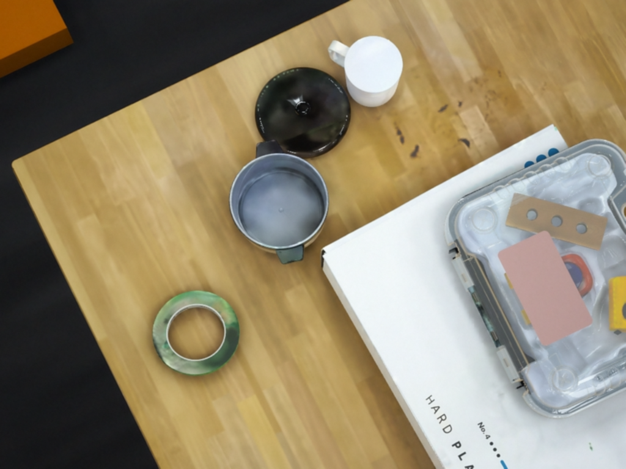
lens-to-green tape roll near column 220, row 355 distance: 7.1 ft.
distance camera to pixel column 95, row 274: 7.3 ft.
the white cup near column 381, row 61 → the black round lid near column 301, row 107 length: 0.4 ft.
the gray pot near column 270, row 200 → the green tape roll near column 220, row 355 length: 0.7 ft.
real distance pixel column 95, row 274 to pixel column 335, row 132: 1.2 ft.
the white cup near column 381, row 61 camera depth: 7.1 ft.
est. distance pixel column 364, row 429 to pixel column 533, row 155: 1.3 ft.
